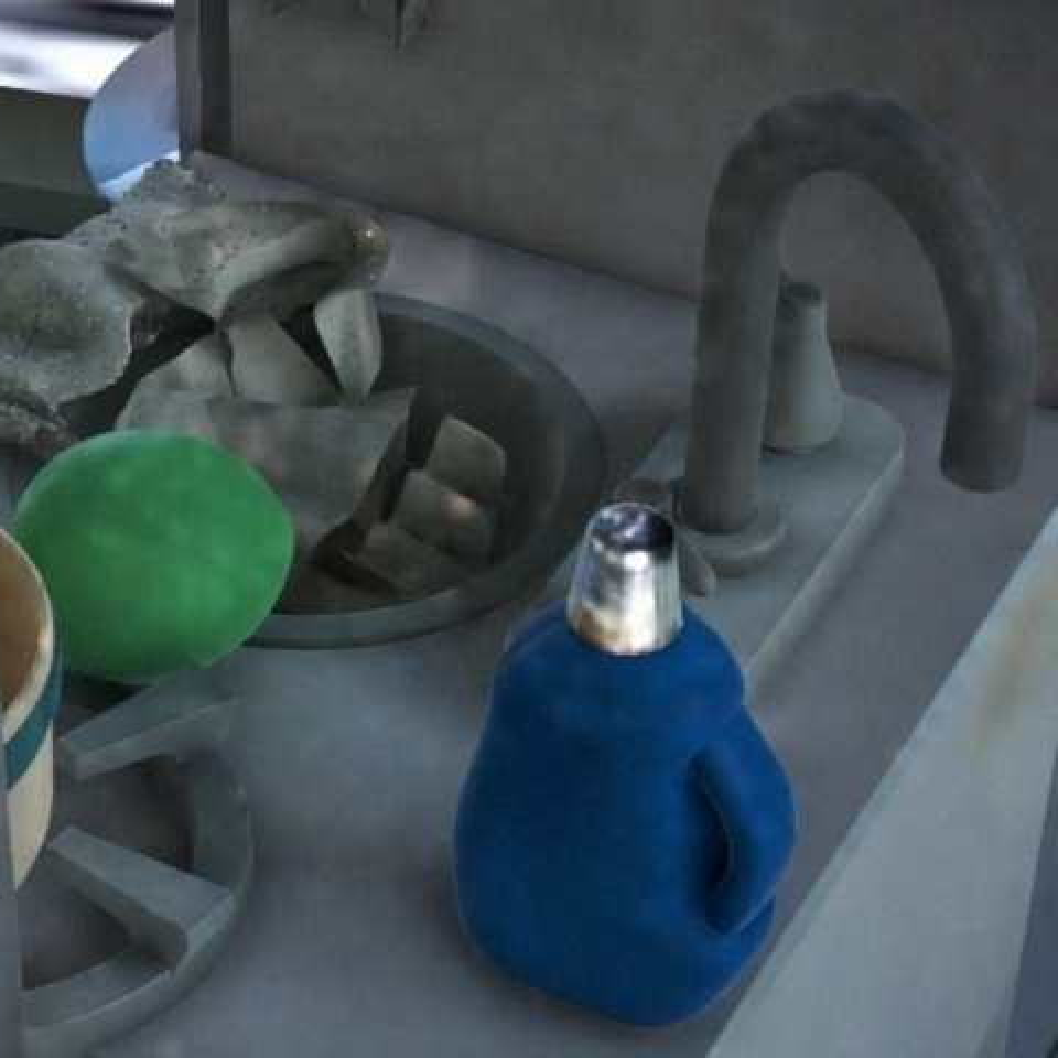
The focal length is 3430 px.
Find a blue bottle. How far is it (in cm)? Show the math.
Location: (611, 832)
Edge pixels: (471, 760), (790, 853)
Apparent size = sqrt((790 - 471)**2 + (853 - 760)**2) = 332 px
True size ~ 7.3 cm
Depth = focal length * true size / apparent size = 3430 * 7.3 / 332 = 75.4 cm
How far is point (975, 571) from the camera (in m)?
0.92
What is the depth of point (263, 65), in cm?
105.4
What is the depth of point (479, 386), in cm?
100.5
